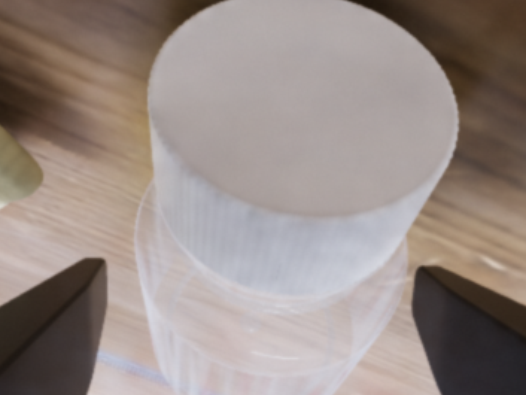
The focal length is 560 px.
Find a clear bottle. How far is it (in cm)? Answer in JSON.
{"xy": [319, 339], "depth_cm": 7.9}
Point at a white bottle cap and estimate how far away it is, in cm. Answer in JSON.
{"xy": [349, 133], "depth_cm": 6.2}
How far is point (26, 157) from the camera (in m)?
0.112
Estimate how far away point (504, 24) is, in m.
0.081
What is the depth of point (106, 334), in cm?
23.8
